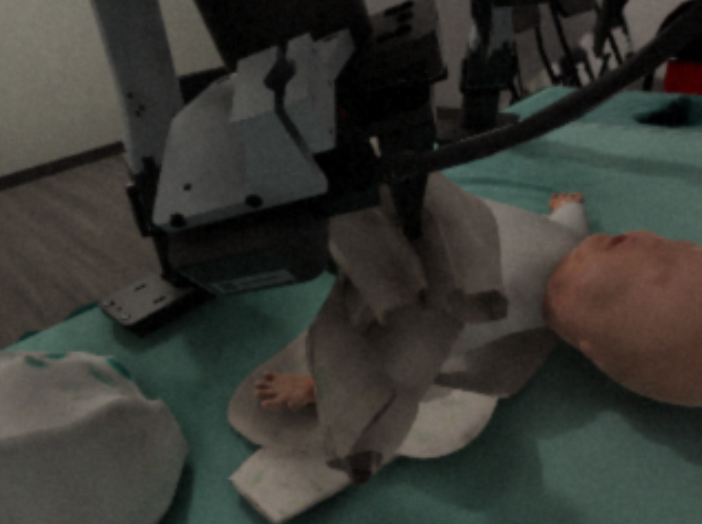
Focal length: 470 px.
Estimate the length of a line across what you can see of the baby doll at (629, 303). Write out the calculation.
Real size ≈ 11.0 cm
Edges: (615, 379), (644, 230)
Apparent size = √((644 − 615)² + (379 − 230)²) = 152 px
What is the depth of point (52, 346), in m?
0.485
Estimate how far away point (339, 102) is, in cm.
15.9
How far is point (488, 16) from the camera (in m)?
0.410
